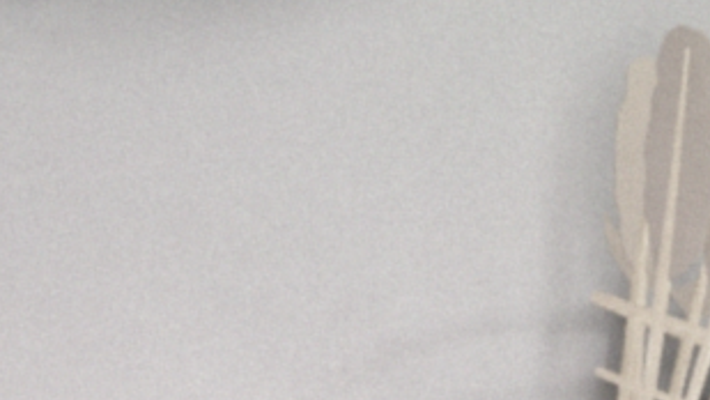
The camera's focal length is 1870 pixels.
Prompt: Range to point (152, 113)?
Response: roughly 279 mm

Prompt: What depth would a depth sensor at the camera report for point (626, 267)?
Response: roughly 284 mm

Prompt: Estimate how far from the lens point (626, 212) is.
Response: roughly 273 mm

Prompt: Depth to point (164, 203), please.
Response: roughly 276 mm

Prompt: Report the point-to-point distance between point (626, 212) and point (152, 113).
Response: roughly 72 mm

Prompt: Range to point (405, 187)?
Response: roughly 282 mm

